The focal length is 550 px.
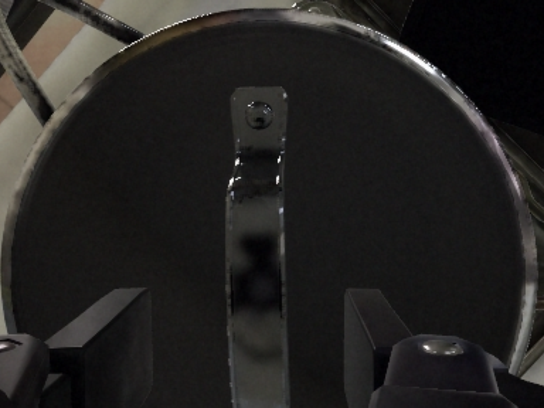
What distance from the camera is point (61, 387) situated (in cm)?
7.3

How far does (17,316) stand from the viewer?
0.18m

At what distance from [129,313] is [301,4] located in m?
0.23

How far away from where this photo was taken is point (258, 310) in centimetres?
13.5

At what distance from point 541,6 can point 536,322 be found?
16.5 centimetres

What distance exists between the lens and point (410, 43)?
0.856 ft

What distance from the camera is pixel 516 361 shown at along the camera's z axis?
17.0 cm

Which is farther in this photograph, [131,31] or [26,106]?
[26,106]

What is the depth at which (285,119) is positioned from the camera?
16.4cm

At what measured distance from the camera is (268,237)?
5.33 inches

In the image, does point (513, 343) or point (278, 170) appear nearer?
point (278, 170)

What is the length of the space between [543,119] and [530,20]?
46mm

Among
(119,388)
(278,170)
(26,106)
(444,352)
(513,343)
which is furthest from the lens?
(26,106)

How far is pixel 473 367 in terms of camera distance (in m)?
0.06

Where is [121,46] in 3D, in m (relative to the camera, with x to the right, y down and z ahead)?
(-0.076, -0.080, 0.281)

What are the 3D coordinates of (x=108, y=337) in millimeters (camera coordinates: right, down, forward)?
(-26, 21, 88)

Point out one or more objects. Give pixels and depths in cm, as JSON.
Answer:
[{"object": "saucepan", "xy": [37, 104], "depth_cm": 18.2}]
